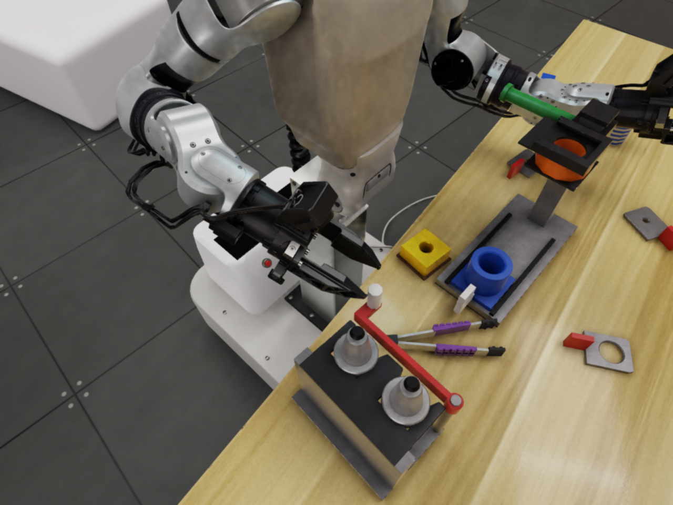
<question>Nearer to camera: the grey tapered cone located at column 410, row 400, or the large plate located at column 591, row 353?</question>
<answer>The grey tapered cone</answer>
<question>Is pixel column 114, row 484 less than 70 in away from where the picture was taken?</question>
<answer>Yep</answer>
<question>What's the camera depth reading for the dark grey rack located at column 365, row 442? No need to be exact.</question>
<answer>16 in</answer>
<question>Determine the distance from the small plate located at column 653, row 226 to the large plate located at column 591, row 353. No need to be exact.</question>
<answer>10 in</answer>
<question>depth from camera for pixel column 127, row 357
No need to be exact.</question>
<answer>52 in</answer>
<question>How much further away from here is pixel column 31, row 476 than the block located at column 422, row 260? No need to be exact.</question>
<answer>22 in</answer>
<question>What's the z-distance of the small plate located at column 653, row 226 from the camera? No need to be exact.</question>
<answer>25 in</answer>
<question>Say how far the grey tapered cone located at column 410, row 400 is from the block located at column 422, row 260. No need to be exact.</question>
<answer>10 in</answer>
